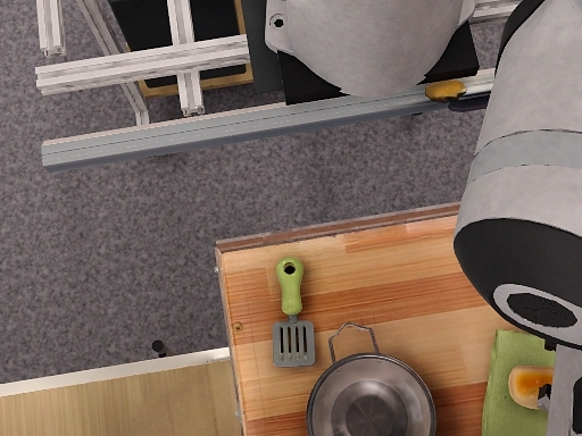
The round metal container located at (x=377, y=392) is at a depth of 66 cm.
Relative to the camera, the spot at (x=341, y=245) sits at a depth of 70 cm.
The spot at (x=341, y=245) and the round metal container located at (x=377, y=392) sit about 12 cm from each other.
